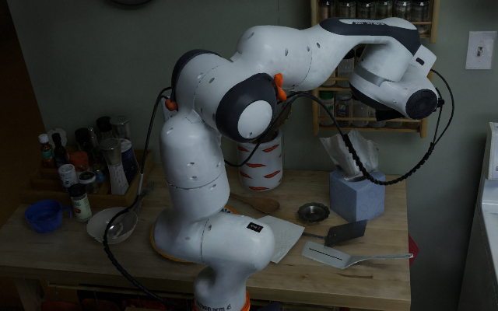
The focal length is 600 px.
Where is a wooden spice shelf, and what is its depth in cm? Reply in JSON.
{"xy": [424, 124], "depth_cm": 169.0}
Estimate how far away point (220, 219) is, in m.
1.17
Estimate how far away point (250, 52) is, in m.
1.00
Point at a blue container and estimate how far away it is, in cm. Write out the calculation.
Position in the image: (47, 222)
Edges: (29, 224), (66, 206)
Size in the image = √((66 - 29)² + (224 - 206)²) = 41 px
Actual size ≈ 11.6 cm
Depth = focal length · actual size / size in the image = 600 · 11.6 / 41 = 169.8 cm
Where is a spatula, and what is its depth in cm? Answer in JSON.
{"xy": [347, 261], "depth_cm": 158.6}
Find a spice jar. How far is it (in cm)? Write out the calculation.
Position in the image: (421, 12)
Edges: (420, 2), (420, 21)
Size in the image = 21 - 2 = 19 px
Actual size ≈ 4.9 cm
Depth = focal length · actual size / size in the image = 600 · 4.9 / 19 = 154.7 cm
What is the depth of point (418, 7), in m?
1.54
